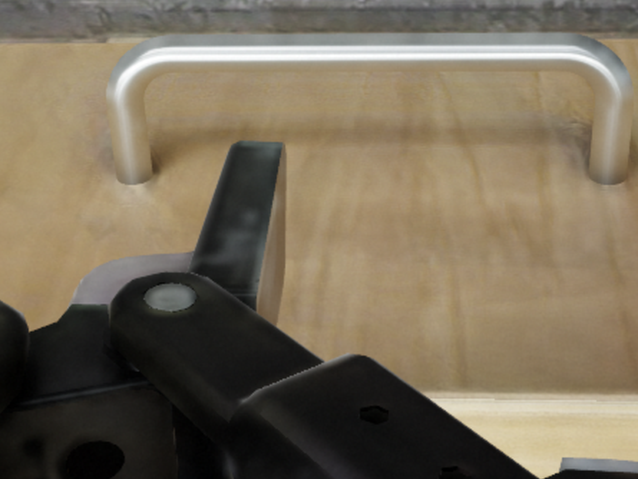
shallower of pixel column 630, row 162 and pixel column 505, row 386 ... Pixel column 505, row 386
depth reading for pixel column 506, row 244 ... 24.8 centimetres
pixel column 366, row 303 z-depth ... 23.2 centimetres
